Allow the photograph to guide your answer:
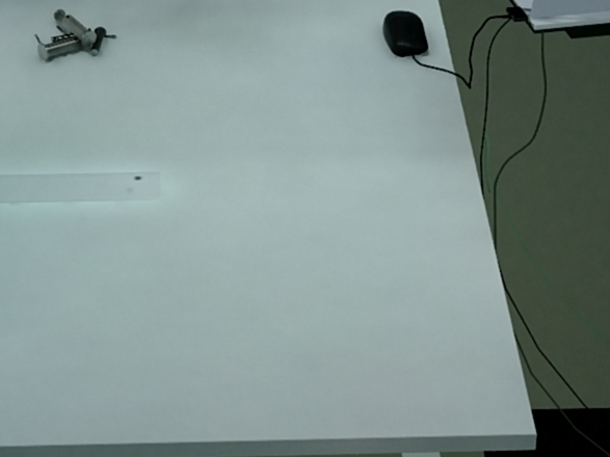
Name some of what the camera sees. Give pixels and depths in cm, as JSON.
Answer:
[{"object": "white strip", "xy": [41, 192], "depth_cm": 338.5}, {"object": "black computer mouse", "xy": [404, 27], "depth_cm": 374.9}]

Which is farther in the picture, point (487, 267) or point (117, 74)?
point (117, 74)

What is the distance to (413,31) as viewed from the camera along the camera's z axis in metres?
3.75

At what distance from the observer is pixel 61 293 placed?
3183 mm

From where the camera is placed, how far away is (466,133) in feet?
11.64

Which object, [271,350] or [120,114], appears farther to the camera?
[120,114]

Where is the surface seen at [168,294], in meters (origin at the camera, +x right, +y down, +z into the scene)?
(-0.183, 0.089, 3.185)

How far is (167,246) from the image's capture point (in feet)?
10.77

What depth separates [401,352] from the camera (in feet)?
10.12

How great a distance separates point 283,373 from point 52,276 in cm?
38.0

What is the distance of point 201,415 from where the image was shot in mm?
2964

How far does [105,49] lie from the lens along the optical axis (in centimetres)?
374.8

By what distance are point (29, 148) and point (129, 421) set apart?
67.6 centimetres

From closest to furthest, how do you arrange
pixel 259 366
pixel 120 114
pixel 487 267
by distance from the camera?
pixel 259 366, pixel 487 267, pixel 120 114

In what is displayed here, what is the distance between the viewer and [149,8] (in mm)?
3864

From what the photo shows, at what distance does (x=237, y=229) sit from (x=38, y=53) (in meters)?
0.58

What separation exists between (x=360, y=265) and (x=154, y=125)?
47.5 cm

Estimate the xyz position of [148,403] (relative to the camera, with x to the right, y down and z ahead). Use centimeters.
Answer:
(-19.8, 22.1, 298.4)
